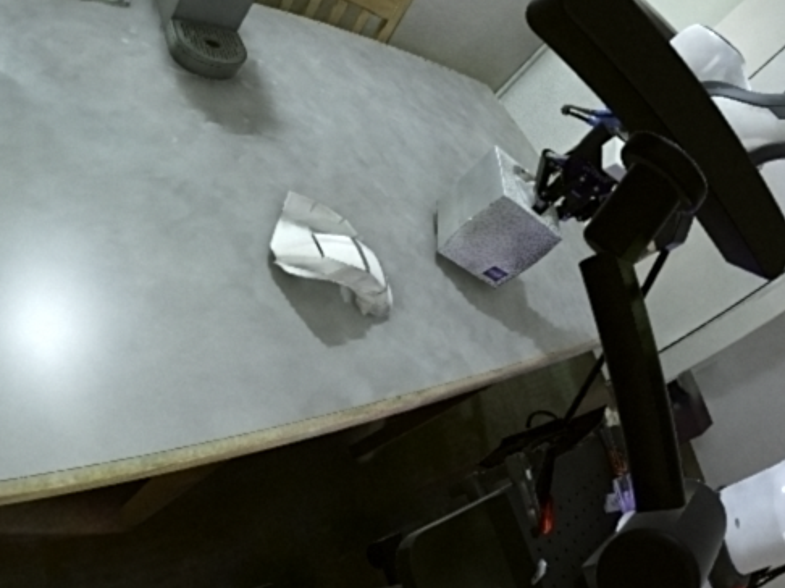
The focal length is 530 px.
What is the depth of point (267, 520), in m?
1.169
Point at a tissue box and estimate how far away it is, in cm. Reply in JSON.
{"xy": [504, 197], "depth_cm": 59.5}
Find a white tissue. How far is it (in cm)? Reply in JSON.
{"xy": [317, 222], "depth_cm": 57.8}
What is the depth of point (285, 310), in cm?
51.0
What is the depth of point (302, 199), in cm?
55.7
